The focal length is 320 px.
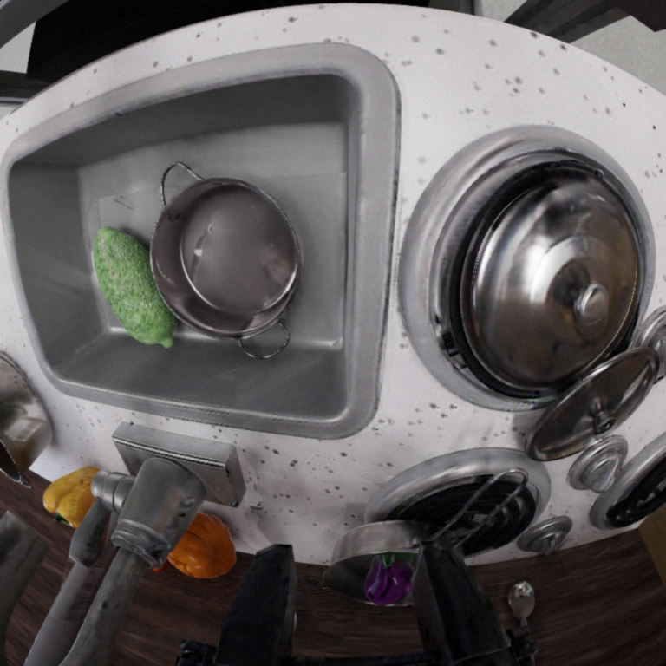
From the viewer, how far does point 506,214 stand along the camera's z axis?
0.298 feet

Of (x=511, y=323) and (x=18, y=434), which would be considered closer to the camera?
(x=511, y=323)

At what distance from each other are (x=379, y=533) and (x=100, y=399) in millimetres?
196

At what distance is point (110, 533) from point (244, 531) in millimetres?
136

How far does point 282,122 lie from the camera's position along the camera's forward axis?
0.154m

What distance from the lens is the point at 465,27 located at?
7.8 centimetres

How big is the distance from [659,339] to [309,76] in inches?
8.31

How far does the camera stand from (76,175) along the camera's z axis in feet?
0.565

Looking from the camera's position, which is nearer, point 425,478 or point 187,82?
point 187,82

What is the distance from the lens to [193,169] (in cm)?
17.5

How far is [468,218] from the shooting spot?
109mm

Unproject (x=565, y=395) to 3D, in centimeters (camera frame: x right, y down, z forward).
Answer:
(10.5, 2.8, 11.8)

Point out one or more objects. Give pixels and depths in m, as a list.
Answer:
- silver metal pot [231,280]: 0.203 m
- faucet lever [93,545]: 0.127 m
- faucet spout [130,576]: 0.109 m
- silver pot lid [568,239]: 0.085 m
- green bitter melon [134,270]: 0.172 m
- silver faucet [156,514]: 0.139 m

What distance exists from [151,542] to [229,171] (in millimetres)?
217

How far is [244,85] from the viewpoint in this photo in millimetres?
98

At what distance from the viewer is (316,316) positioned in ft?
0.691

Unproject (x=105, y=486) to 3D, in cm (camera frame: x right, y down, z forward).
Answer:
(-14.1, 9.5, 15.0)

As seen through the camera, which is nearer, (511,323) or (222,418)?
(511,323)
